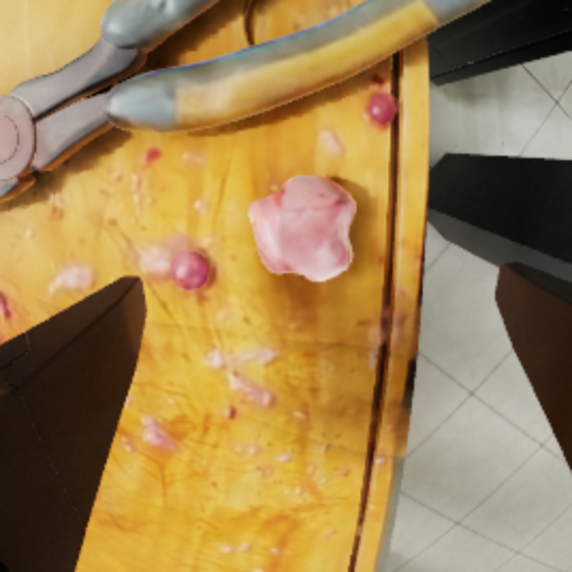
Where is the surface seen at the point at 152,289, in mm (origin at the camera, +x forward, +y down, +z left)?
(151, 2, 42)

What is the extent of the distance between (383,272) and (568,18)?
0.409 m

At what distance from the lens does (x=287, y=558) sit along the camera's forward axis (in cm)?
18.7

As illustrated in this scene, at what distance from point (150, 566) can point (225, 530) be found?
4.3cm

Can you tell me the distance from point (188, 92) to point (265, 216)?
3.9 cm

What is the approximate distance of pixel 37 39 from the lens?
12.6 centimetres

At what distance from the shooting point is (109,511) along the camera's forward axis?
178 millimetres

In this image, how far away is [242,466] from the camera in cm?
17.1

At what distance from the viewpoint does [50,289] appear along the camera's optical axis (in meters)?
0.150

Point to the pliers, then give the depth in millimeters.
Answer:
(60, 107), 125 millimeters

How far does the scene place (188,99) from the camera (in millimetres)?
119

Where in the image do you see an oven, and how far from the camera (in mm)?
(570,41), 404 mm

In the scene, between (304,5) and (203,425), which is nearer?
(304,5)

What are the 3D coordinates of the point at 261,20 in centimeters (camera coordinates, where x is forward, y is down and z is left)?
(13.2, -8.0, 0.8)

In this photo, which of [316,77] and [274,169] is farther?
[274,169]

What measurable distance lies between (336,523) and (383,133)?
0.487 ft

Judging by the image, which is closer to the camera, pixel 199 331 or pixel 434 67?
pixel 199 331

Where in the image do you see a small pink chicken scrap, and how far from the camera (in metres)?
(314, 212), 0.129 metres

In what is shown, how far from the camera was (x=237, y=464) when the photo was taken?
17.1 centimetres

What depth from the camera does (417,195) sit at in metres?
0.146
